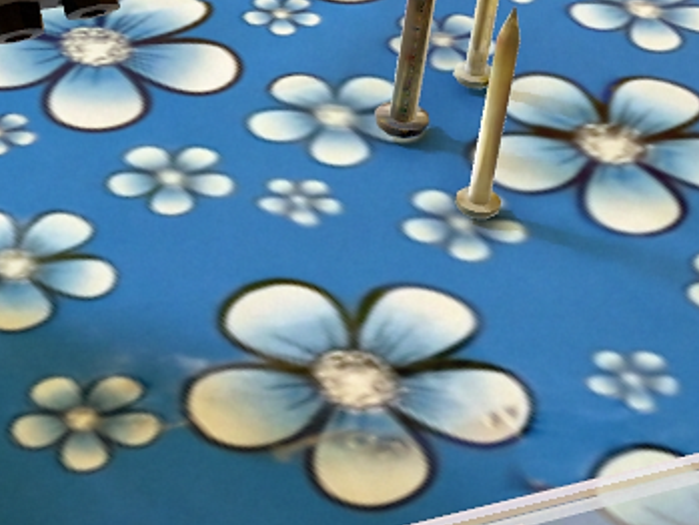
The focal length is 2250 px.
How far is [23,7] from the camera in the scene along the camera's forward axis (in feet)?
0.705

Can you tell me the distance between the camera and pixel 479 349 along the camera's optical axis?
0.413 m

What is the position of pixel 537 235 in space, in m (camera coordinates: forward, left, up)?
(0.445, -0.037, 0.005)

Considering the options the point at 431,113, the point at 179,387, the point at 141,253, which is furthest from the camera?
the point at 431,113

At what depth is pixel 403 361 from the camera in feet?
1.338

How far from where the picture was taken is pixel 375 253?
434 millimetres

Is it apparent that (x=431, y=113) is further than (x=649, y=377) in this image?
Yes

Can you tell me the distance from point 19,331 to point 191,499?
2.03 inches

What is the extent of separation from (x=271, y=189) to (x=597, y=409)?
0.085m

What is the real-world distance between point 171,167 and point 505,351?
8.1cm

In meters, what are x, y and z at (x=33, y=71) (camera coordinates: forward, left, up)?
(0.471, 0.066, 0.040)

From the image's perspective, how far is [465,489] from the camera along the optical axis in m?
0.382

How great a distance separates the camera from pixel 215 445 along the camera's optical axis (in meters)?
0.383

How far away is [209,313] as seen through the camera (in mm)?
412

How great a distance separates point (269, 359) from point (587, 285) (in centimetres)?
6.9

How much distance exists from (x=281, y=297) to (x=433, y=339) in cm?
2.9

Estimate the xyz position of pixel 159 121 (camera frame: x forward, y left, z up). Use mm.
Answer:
(462, 39, 29)

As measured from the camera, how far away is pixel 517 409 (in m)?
0.401

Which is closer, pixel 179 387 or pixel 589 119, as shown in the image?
pixel 179 387

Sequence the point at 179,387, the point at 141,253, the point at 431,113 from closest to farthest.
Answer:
the point at 179,387, the point at 141,253, the point at 431,113

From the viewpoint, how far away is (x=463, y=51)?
0.500 meters

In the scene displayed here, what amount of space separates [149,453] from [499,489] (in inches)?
2.34
